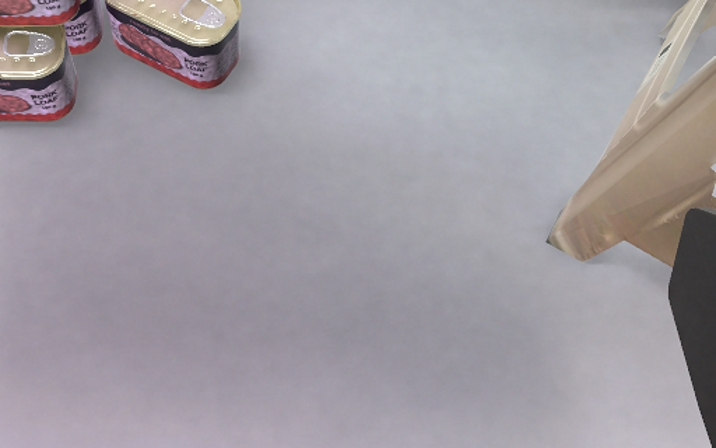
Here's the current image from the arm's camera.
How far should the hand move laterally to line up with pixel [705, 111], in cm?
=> 20.6 centimetres to the right.
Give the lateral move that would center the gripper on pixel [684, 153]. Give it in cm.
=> 20.4 centimetres to the right.
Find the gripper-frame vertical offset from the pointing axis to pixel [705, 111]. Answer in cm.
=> 12.3 centimetres down.
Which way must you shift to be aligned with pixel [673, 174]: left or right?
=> Right.
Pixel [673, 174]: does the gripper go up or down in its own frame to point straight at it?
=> Down.
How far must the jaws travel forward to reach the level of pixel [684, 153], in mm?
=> About 349 millimetres.
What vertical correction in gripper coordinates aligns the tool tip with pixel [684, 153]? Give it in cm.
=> 15.5 centimetres down.
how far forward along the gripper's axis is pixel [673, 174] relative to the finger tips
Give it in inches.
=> About 14.0 inches.
